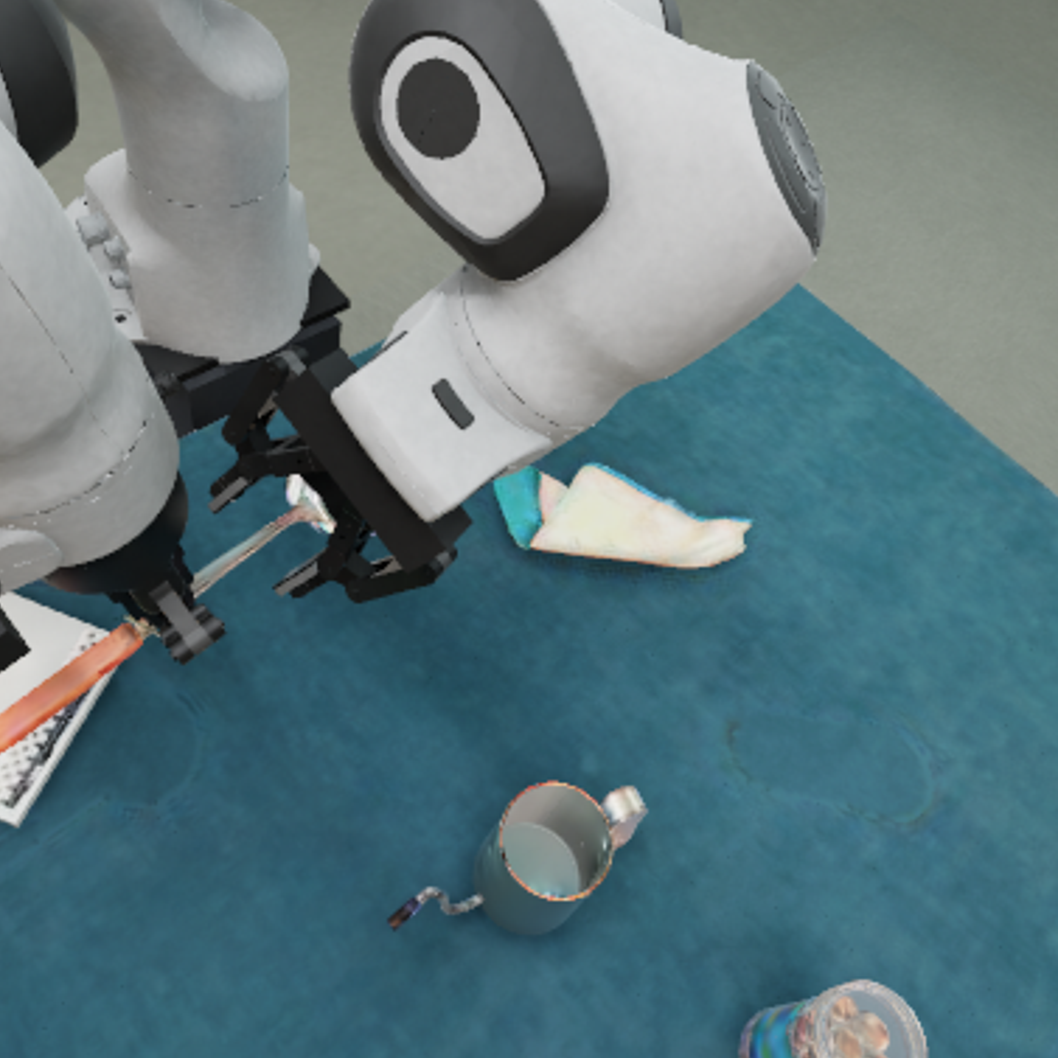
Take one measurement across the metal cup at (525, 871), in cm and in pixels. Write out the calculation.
Actual span ≈ 6.4 cm
Endpoints: (489, 833), (569, 917)
Span in pixels = √((569 − 489)² + (917 − 833)²) = 116 px
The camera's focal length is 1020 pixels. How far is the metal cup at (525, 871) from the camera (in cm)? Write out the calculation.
Distance from the camera = focal length × actual span / span in pixels = 1020 × 6.4 / 116 = 56.3 cm
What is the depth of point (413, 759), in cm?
64.7
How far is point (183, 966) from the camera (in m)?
0.561
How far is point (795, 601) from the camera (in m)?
0.761
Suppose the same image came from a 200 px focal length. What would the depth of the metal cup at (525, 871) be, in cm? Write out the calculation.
Distance from the camera = focal length × actual span / span in pixels = 200 × 6.4 / 116 = 11.0 cm
